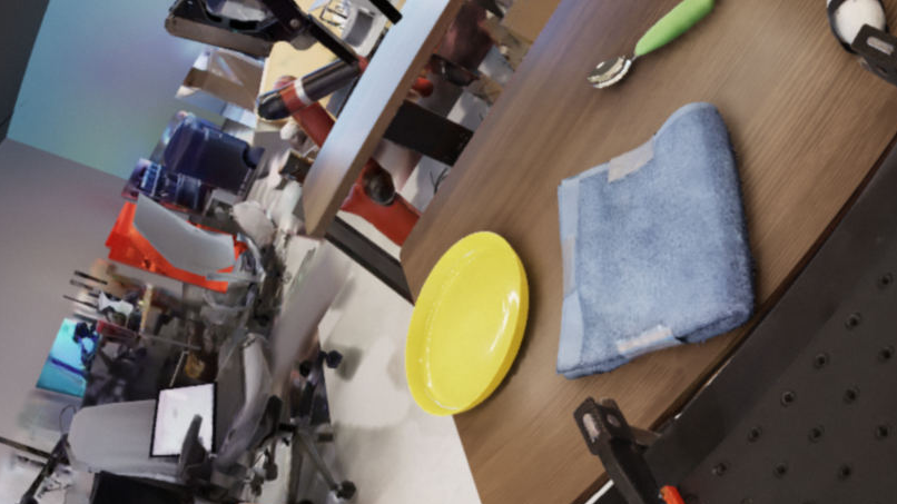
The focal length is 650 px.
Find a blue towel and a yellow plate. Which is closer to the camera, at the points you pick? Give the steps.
Blue towel: at (683, 287), depth ≈ 38.9 cm
Yellow plate: at (486, 292), depth ≈ 62.0 cm
Comparison: 38.9 < 62.0
Closer: blue towel
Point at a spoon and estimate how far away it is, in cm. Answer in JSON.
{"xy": [691, 8], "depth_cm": 45.6}
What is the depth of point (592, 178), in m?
0.502
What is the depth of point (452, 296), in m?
0.674
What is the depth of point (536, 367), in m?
0.532
